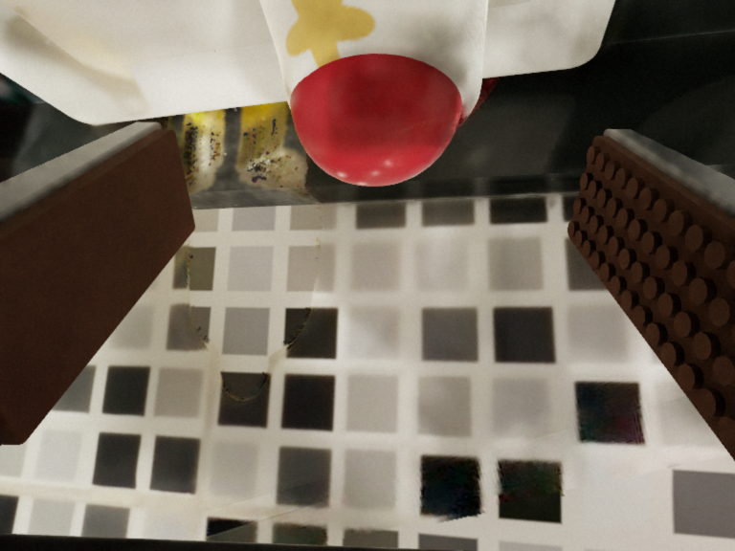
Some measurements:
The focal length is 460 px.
Compared with the spot at pixel [104, 289], the spot at pixel [9, 21] is farther from the lens by 12.4 centimetres.
The spot at pixel [612, 254] appears at a camera distance of 7.2 centimetres.
Seen from the camera, the spot at pixel [451, 95] lies at a depth of 12.3 centimetres.
